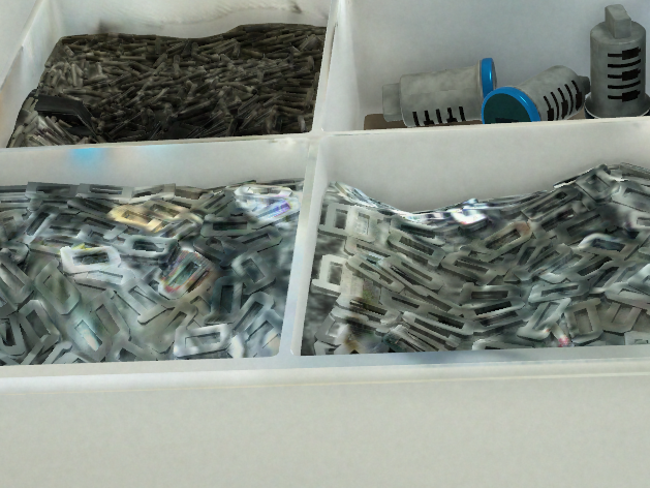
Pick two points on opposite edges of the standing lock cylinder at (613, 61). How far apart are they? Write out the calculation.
Actual span ≈ 1.3 cm
Endpoints: (590, 61), (645, 61)
Span in the image = 645 - 590 = 55 px
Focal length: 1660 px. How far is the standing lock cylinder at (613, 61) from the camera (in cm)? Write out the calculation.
Depth = focal length * actual span / span in the image = 1660 * 1.3 / 55 = 39.2 cm
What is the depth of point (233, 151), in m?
0.35
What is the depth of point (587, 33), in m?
0.41
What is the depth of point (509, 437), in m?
0.29
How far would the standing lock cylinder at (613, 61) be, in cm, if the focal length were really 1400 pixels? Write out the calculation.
Depth = focal length * actual span / span in the image = 1400 * 1.3 / 55 = 33.1 cm
